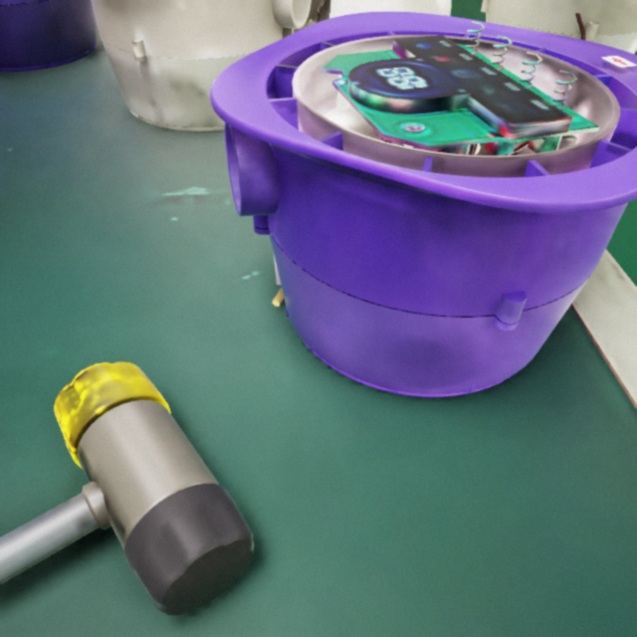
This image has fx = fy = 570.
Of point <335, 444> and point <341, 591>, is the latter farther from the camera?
no
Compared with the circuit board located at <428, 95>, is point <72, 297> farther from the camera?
yes
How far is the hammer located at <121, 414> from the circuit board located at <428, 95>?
5.4 inches
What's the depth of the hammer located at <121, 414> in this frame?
6.7 inches
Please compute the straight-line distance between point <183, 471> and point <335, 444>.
2.4 inches
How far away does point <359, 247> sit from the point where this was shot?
6.7 inches
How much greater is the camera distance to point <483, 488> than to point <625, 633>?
1.3 inches
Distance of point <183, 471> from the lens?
6.2 inches
